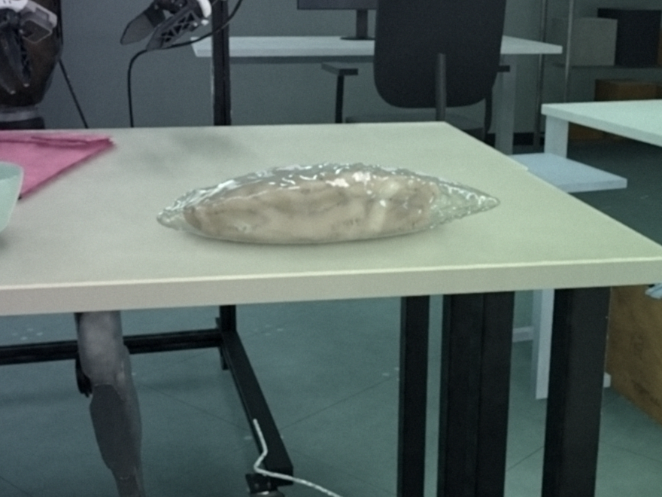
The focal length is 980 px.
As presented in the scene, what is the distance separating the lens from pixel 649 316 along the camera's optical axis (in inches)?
90.87

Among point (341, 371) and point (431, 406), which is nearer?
point (431, 406)

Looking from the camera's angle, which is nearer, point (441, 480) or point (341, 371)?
point (441, 480)

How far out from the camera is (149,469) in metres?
2.09

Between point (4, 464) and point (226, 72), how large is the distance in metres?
1.01

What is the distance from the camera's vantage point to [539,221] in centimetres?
96.1

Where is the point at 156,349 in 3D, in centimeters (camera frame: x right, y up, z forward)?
(-43.9, -25.5, 248.5)

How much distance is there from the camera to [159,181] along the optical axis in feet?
3.76

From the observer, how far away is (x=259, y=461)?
6.028 feet

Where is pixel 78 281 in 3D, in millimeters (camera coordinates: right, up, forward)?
(-198, -26, 774)

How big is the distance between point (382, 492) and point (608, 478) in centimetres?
47.8

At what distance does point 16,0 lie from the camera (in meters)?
1.35

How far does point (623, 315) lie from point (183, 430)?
110.1 cm

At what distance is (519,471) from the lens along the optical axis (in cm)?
207.9

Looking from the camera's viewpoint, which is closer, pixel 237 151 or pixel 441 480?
pixel 237 151

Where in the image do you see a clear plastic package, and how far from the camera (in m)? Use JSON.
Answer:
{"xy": [344, 193], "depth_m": 0.865}

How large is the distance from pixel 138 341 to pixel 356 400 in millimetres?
566

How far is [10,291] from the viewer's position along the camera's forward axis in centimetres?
76.4
